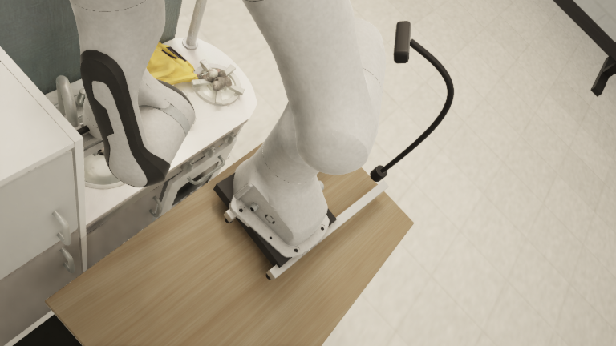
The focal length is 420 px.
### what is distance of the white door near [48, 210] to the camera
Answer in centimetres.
62.0 cm.

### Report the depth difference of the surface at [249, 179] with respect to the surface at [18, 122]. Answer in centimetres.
25.9 cm.

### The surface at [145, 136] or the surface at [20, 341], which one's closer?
The surface at [145, 136].

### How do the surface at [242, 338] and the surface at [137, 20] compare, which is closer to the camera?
The surface at [137, 20].

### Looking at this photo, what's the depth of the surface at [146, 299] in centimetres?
72.8 cm.

